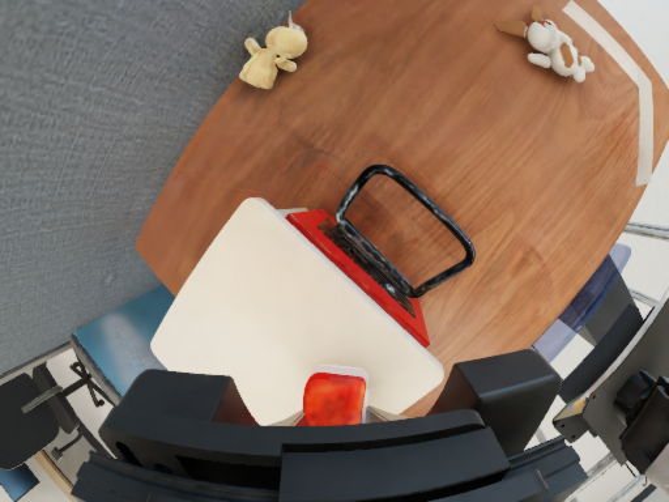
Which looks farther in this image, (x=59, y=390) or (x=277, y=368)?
(x=59, y=390)

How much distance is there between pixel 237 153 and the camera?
256 millimetres

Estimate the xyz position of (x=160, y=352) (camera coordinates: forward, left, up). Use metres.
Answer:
(0.185, 0.131, -0.076)

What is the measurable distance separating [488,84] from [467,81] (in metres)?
0.02

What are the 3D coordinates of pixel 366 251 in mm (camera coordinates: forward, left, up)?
(200, -22, 0)

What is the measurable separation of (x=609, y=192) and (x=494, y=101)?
15.0 centimetres

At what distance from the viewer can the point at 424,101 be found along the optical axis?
0.22m

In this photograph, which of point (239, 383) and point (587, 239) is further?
point (587, 239)

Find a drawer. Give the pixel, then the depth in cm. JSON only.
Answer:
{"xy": [396, 302], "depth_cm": 18.2}

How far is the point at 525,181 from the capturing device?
0.702 ft

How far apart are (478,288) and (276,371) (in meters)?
0.18

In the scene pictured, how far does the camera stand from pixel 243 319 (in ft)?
0.54

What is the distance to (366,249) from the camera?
20.0cm

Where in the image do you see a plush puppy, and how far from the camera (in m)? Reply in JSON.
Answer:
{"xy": [566, 54], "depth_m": 0.159}

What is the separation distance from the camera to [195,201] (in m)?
0.27

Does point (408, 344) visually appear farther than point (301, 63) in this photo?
No

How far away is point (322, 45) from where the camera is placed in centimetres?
22.5

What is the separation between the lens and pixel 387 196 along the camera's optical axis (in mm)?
239

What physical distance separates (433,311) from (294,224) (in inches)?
6.02
